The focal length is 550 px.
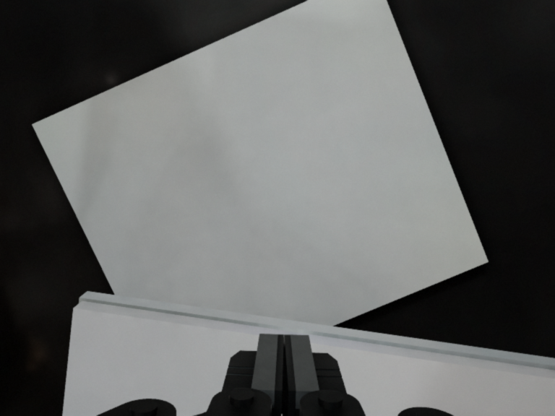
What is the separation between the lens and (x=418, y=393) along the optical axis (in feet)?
0.94

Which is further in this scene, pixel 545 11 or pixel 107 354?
pixel 545 11

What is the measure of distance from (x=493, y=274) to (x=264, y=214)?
191 mm

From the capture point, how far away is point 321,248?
1.412ft

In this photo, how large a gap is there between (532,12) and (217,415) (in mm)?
419

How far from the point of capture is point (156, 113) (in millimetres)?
417

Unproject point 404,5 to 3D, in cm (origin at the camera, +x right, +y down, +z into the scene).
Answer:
(9.6, -15.3, 41.8)

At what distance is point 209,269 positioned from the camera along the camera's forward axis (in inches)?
17.05

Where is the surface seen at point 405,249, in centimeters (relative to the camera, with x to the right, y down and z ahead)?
(9.9, 3.2, 43.0)

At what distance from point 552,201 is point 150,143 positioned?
12.48 inches

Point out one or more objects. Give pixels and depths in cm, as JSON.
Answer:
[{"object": "panel", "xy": [295, 123], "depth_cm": 41.7}]

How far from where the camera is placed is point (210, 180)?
0.42m

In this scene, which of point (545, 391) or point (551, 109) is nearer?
point (545, 391)

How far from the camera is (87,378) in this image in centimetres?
28.9

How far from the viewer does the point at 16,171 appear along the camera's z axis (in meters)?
0.44

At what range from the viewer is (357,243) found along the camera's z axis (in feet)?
1.41

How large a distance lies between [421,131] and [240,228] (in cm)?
15.6
